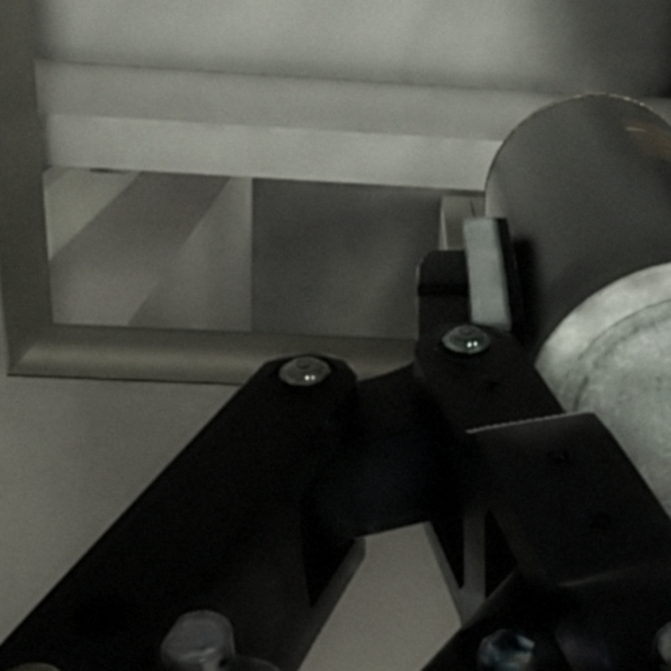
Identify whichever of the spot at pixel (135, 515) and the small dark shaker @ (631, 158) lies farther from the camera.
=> the small dark shaker @ (631, 158)
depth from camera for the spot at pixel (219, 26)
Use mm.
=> 444 mm
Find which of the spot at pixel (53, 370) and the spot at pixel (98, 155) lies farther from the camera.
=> the spot at pixel (98, 155)
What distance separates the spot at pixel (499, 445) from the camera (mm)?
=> 98 mm
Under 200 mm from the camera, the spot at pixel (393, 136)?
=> no
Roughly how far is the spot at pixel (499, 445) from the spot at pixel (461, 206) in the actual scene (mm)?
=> 591 mm
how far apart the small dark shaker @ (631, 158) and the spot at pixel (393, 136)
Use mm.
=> 186 mm
